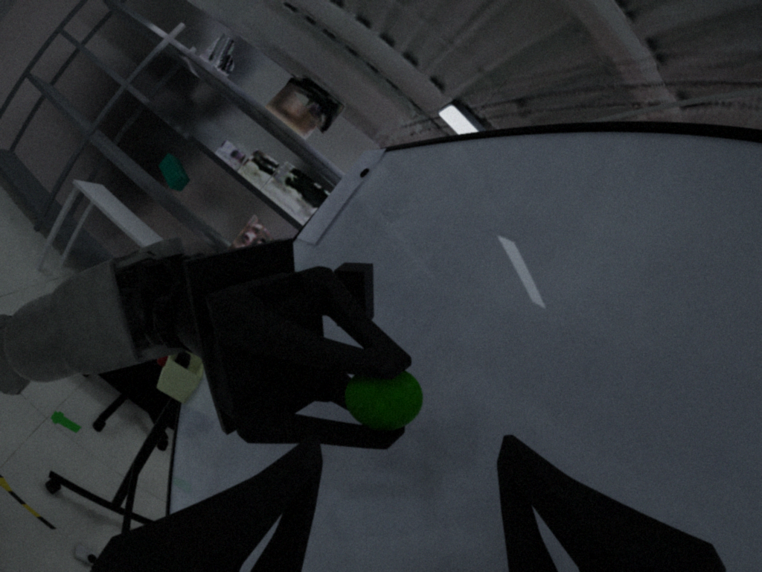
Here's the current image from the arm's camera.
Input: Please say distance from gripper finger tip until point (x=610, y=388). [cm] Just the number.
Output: 14
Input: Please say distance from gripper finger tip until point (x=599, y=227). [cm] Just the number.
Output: 23
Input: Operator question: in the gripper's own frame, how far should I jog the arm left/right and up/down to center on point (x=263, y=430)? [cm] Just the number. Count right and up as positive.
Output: (-7, -2)
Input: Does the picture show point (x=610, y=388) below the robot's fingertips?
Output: no
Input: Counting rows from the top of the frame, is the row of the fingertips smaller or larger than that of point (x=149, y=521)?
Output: smaller
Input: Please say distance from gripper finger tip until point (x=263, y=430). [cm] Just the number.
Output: 7
